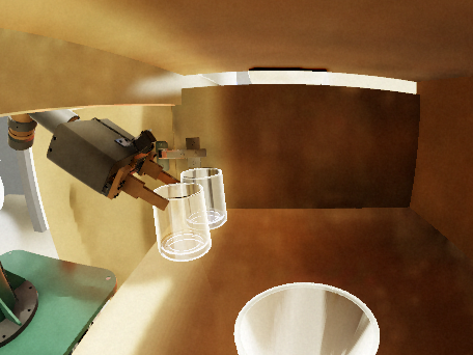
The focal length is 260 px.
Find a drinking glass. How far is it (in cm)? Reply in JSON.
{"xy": [186, 213], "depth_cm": 30.7}
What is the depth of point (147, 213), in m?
0.54
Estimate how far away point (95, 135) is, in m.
0.27
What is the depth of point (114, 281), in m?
0.48
